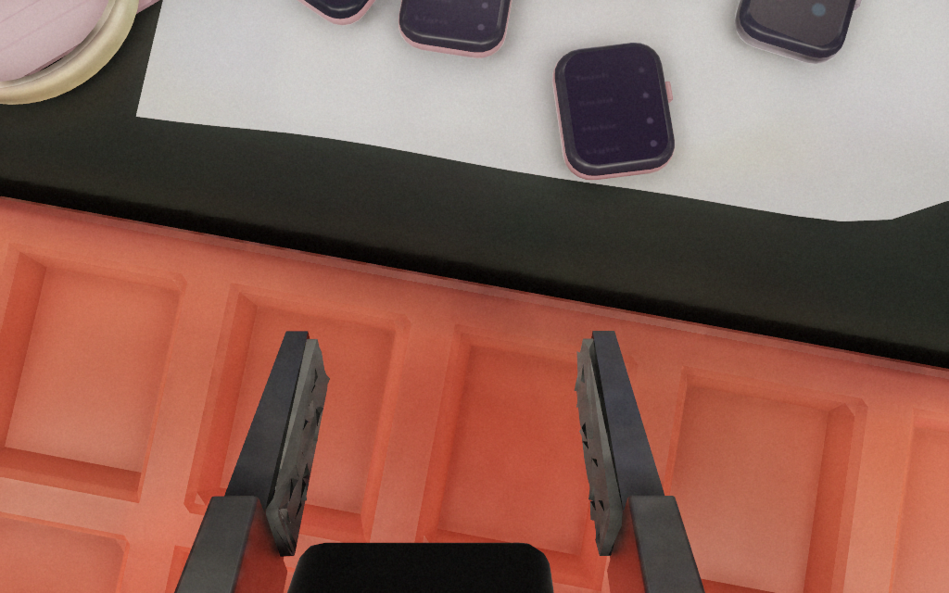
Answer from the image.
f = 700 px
Query: From fingertips to the beige ring, what's the distance? Roughly is fine.
Result: 0.19 metres
Query: How far across, left or right, is the surface at [9, 432] from the jaws? Roughly is fine.
Result: 0.14 metres left
Query: How much left-right adjustment before the fingers are lined up with the surface at [825, 519]? Roughly is fine.
Result: 0.11 metres right
